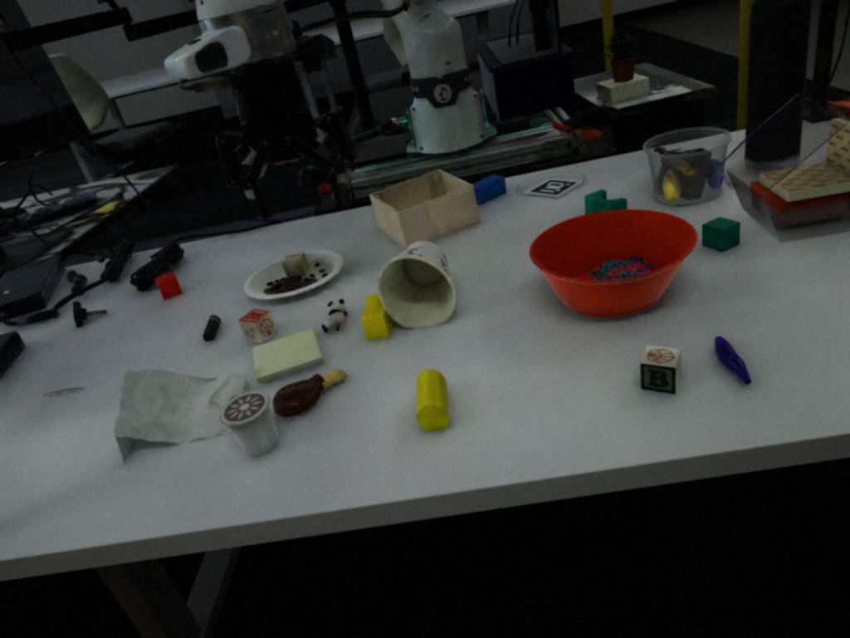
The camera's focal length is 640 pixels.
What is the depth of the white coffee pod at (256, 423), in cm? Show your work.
Real size ≈ 6.2 cm
Opposite edges: (235, 397), (275, 447)
Size in pixels = √((275 - 235)² + (447 - 397)²) = 64 px
Distance = focal length · real size / size in pixels = 640 · 6.2 / 64 = 62.0 cm
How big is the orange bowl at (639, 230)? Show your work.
Real size ≈ 15.6 cm
Opposite edges: (533, 263), (682, 263)
Size in pixels = 682 - 533 = 149 px
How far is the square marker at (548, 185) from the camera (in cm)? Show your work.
Real size ≈ 11.8 cm
Opposite edges: (516, 190), (588, 181)
Size in pixels = √((588 - 516)² + (190 - 181)²) = 73 px
Distance = focal length · real size / size in pixels = 640 · 11.8 / 73 = 103.5 cm
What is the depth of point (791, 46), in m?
0.834
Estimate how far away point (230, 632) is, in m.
1.299
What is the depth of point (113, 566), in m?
1.072
